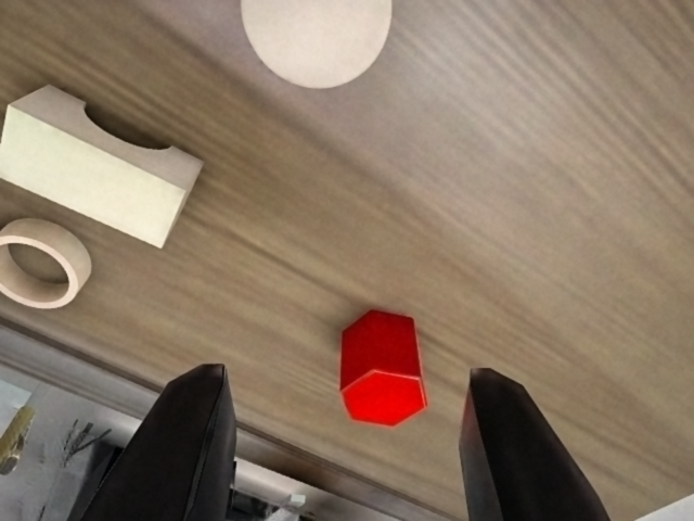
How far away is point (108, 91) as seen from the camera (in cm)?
18.4

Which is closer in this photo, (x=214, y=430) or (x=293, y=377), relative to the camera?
(x=214, y=430)

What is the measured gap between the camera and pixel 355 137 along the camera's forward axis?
19.3 centimetres

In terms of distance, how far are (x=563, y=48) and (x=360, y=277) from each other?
0.124m

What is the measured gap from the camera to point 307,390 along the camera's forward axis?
280mm

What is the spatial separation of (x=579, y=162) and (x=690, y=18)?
0.189 feet

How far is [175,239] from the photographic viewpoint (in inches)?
8.72

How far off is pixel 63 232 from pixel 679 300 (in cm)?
29.0

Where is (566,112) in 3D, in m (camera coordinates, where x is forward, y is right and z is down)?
(0.187, 0.084, -0.056)

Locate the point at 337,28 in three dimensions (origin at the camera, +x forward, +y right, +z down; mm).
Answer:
(94, -2, -44)

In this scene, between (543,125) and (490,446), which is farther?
(543,125)

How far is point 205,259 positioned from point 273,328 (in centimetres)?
5.1

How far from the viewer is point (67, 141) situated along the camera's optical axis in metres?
0.167

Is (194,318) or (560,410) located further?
(560,410)

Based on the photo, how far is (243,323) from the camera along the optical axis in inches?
9.88

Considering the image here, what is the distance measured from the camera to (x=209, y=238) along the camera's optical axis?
22.1cm

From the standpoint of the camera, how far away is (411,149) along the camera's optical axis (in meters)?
0.196
